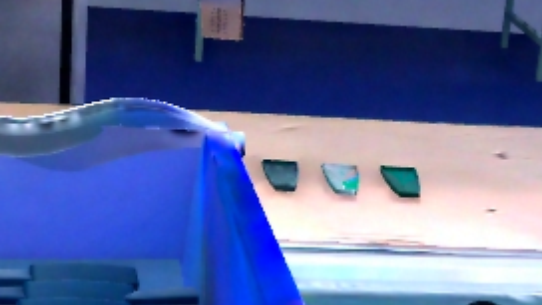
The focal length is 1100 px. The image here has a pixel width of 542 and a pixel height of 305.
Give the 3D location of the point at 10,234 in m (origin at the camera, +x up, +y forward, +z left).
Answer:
(-0.065, 0.879, 0.208)

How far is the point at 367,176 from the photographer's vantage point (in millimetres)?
1149

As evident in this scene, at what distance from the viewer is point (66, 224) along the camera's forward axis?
2.898 feet

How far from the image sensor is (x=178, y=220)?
896 mm

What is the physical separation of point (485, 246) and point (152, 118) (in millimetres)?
337

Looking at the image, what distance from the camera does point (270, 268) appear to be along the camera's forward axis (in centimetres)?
61.7

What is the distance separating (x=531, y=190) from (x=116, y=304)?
533 mm

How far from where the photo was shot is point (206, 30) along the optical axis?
1.046 meters

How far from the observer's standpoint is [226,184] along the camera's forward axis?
74.8 cm

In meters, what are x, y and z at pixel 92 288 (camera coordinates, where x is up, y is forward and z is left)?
(-0.098, 0.799, 0.129)

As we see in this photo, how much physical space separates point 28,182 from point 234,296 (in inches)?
10.85

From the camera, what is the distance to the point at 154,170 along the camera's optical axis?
88.0cm

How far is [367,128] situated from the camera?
1306 millimetres

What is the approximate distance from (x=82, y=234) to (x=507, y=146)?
58.6 centimetres

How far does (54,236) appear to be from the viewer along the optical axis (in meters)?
0.885

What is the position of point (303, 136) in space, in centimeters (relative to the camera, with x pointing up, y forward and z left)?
(1.8, 125.9, -3.8)
